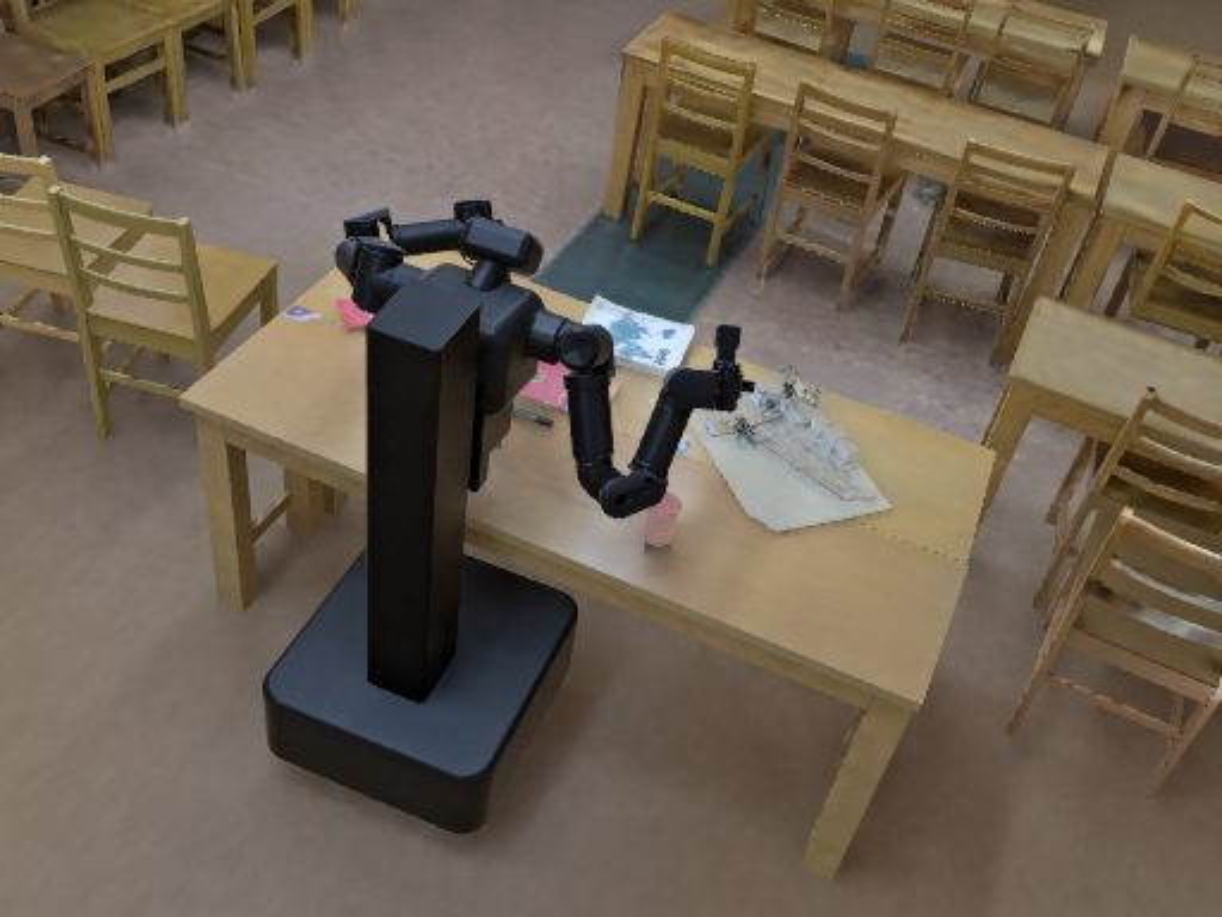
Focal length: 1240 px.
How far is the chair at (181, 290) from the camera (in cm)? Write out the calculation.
Real size ≈ 58.0 cm
Endpoints: (78, 312), (276, 271)
Size in pixels = √((276 − 78)² + (312 − 271)²) = 202 px
Distance from the camera = focal length × real size / size in pixels = 1240 × 58.0 / 202 = 356.0 cm
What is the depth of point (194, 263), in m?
3.283
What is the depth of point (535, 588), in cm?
315.0
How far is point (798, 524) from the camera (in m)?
2.825
